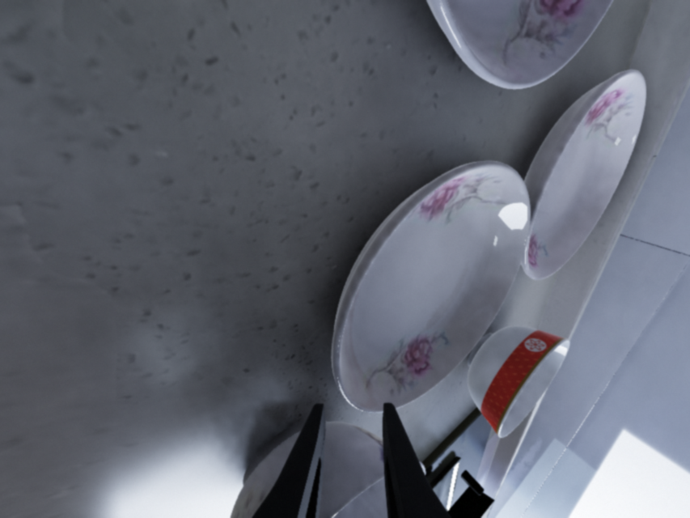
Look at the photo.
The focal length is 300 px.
Tell me the distance from the viewpoint to the white flower plate at [378, 342]. Reply in plain English.
Approximately 180 mm.
Tell me the distance from the viewpoint to the black kitchen equipment at [478, 504]. Reply in plain English.
Approximately 365 mm.
Tell me the distance from the viewpoint to the surface at [352, 2]. Reply in plain English.
Approximately 98 mm.
Tell me the distance from the viewpoint to the surface at [288, 490]. Reply in plain English.
Approximately 73 mm.
Tell me the distance from the viewpoint to the surface at [476, 72]. Reply in plain English.
Approximately 107 mm.
Tell me the distance from the viewpoint to the surface at [226, 209]. Reply in plain English.
Approximately 104 mm.
